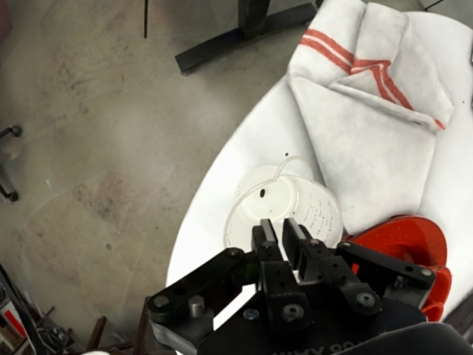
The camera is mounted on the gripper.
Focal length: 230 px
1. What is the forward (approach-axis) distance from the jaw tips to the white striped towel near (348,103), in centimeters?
Around 3.9 centimeters to go.
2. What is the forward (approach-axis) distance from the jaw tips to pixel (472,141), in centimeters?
Around 6.4 centimeters to go.
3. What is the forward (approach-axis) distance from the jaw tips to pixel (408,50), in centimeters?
Around 4.1 centimeters to go.
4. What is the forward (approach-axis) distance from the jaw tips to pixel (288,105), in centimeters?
Around 6.7 centimeters to go.
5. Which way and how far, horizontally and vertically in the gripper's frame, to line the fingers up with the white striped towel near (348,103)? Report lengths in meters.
The gripper should go 0.073 meters right and 0.097 meters up.
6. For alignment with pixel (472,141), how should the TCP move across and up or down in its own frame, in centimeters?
The sideways and vertical offset from the gripper's axis to pixel (472,141) is 33.2 centimeters right and 7.0 centimeters up.
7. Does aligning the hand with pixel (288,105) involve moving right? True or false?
true
